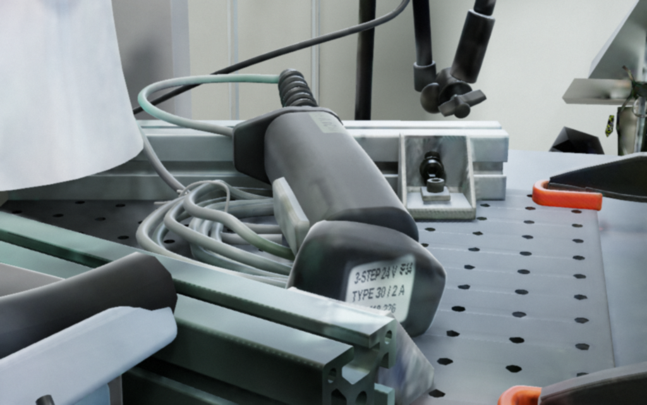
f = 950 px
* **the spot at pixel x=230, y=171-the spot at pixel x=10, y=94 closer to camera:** The spot at pixel x=10, y=94
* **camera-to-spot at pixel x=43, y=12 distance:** 0.419 m
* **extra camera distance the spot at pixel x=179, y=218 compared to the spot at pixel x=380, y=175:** 0.061 m
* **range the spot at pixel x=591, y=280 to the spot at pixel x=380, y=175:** 0.110 m
